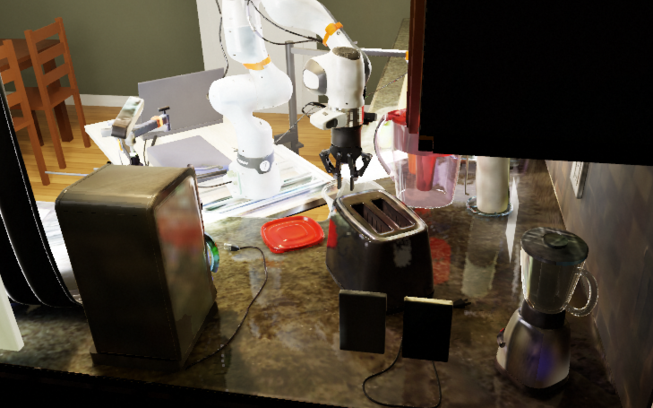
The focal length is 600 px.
> In this picture, how far from the camera is the blender jug seen at (x=552, y=255)?
About 974 mm
> Is the white paper towel roll seen at (x=490, y=180) or is the spot at (x=167, y=358) the farther one from the camera?
The white paper towel roll seen at (x=490, y=180)
> Between the red container lid seen at (x=295, y=238) and the steel coffee maker seen at (x=141, y=282), which is nearer the lens?
The steel coffee maker
> how about the spot at (x=591, y=215), is it farther than 800 mm from the camera
Yes
> I'd like the distance from the camera to the spot at (x=562, y=252).
About 981 mm
> From the camera's point of view, which is nearer: the spot at (x=471, y=325) or the spot at (x=646, y=97)?
The spot at (x=646, y=97)
> I'd like to know the distance between the spot at (x=471, y=325) and the white paper towel roll seen at (x=490, y=180).
About 498 mm
> What's the distance from my viewpoint to the spot at (x=521, y=214)?
About 1667 mm
